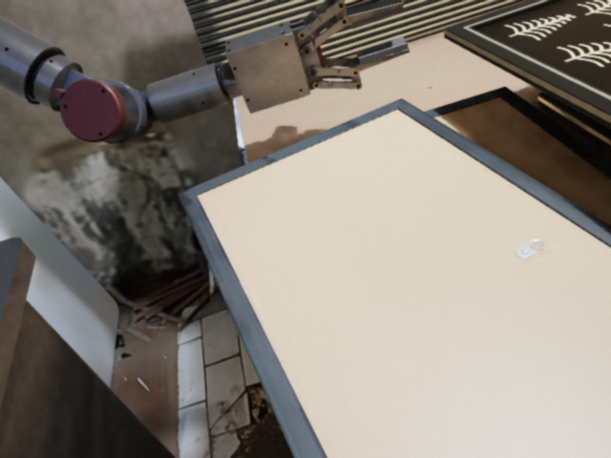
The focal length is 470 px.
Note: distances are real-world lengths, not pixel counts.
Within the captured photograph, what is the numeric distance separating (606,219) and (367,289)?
221mm

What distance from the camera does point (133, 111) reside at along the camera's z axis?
21.20 inches

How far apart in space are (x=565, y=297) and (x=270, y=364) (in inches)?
8.88

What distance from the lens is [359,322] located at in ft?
1.209

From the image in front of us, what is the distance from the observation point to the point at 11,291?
261mm

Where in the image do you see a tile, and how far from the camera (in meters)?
[195, 447], 1.361 meters

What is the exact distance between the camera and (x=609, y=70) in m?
0.411

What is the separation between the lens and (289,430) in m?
0.314

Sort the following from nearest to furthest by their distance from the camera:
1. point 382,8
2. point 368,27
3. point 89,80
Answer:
point 89,80 < point 382,8 < point 368,27

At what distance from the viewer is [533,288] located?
358 millimetres

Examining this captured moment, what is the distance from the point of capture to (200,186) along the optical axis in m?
0.556

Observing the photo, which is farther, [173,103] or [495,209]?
[173,103]

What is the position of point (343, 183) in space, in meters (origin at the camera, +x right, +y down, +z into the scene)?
(0.041, -0.049, 0.505)

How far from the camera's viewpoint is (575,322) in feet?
1.081

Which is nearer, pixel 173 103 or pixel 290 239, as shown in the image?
pixel 290 239

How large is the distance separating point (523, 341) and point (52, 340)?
318 millimetres

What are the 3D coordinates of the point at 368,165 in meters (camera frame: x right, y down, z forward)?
(0.070, -0.070, 0.520)

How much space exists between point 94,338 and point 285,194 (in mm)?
1356
